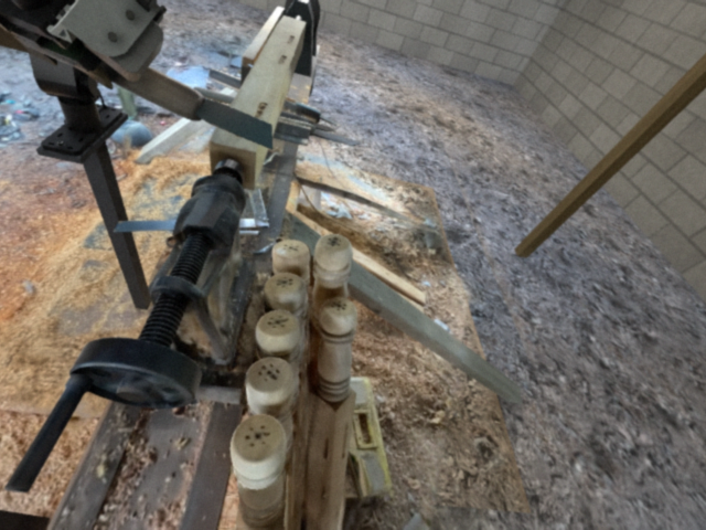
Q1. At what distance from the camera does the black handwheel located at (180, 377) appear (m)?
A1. 0.241

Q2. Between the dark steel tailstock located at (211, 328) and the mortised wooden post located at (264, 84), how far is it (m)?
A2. 0.490

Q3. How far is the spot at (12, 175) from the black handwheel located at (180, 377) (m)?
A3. 2.059

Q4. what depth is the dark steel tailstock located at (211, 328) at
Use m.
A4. 0.359

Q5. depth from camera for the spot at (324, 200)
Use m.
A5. 2.070

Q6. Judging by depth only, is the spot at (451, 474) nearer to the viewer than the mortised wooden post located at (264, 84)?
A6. nope

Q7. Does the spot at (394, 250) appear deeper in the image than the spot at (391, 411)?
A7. yep

